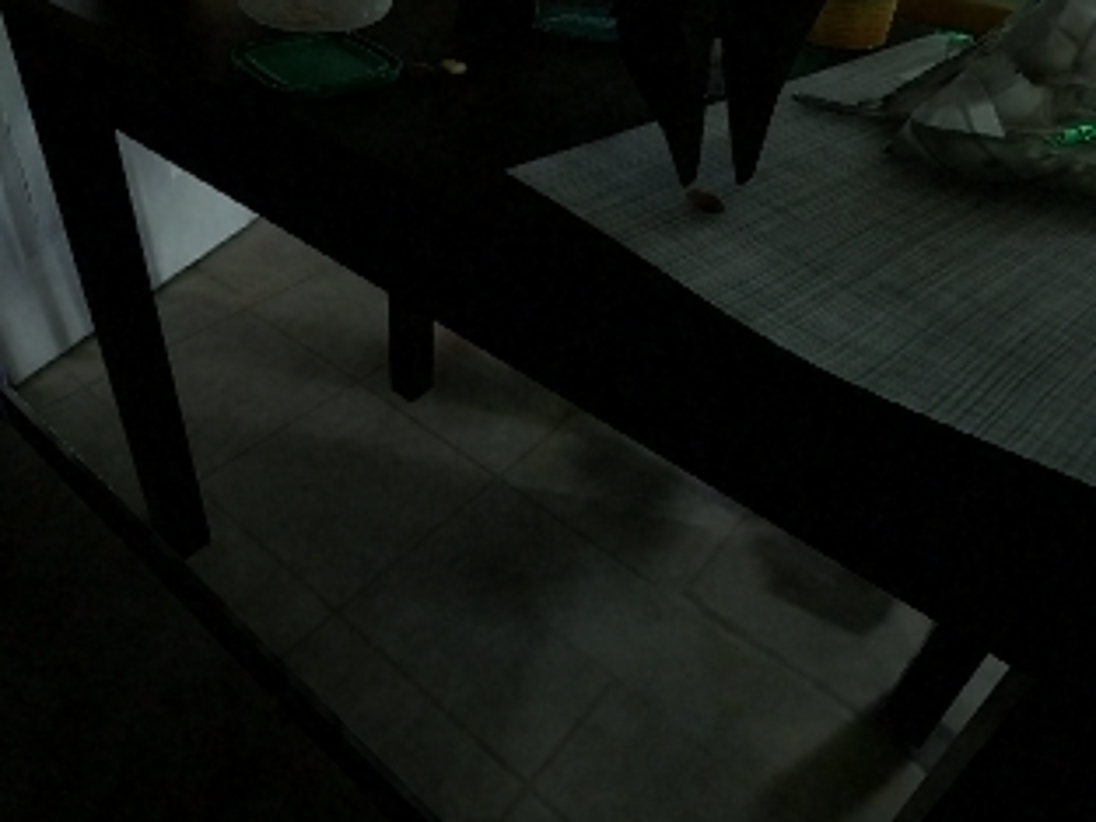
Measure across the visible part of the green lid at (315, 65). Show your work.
Actual size ≈ 9.1 cm
Opposite edges: (249, 77), (391, 53)
Size in pixels = √((391 - 249)² + (77 - 53)²) = 144 px
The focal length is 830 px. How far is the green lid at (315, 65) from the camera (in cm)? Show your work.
Depth = focal length · actual size / size in pixels = 830 · 9.1 / 144 = 52.5 cm
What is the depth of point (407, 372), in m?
1.325
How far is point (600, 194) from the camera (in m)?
0.407
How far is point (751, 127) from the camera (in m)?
0.383
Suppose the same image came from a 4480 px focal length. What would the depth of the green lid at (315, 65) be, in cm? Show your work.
Depth = focal length · actual size / size in pixels = 4480 · 9.1 / 144 = 283.1 cm
